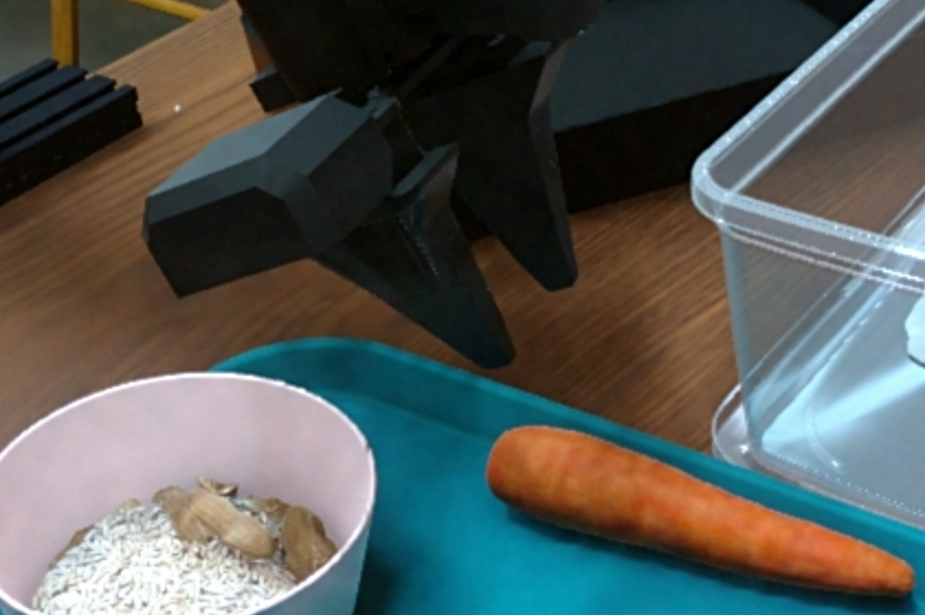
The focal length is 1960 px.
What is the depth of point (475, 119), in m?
0.586
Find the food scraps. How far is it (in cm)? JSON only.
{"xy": [297, 539], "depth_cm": 59.9}
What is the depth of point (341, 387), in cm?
68.0
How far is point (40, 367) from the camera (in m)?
0.726
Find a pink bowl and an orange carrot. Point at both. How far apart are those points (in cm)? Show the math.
Pink bowl: pixel (58, 477), depth ≈ 60.7 cm
Orange carrot: pixel (701, 515), depth ≈ 57.4 cm
Difference in the image plane ≈ 19.3 cm
Depth difference = 60.7 - 57.4 = 3.3 cm
Distance = √(difference in the image plane² + depth difference²) = √(19.3² + 3.3²) = 19.6 cm
